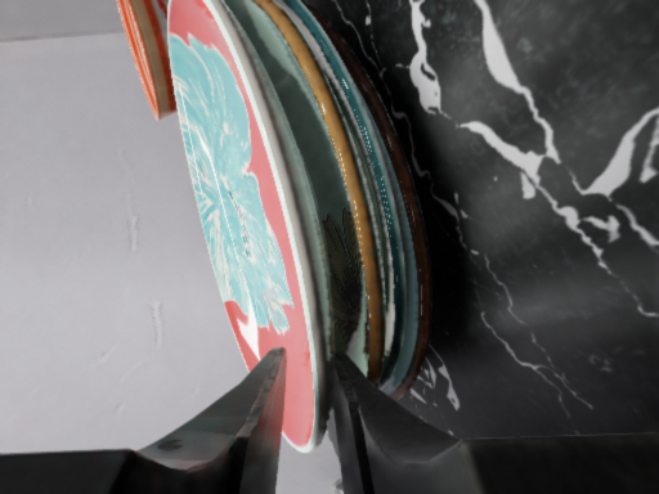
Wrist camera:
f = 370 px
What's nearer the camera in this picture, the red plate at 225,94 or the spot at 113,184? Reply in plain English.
It looks like the red plate at 225,94 is nearer.
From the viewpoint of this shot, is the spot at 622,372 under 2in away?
Nope
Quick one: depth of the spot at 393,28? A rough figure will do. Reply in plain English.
Roughly 5in from the viewpoint.
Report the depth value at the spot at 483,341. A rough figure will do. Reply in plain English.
The depth is 6in.
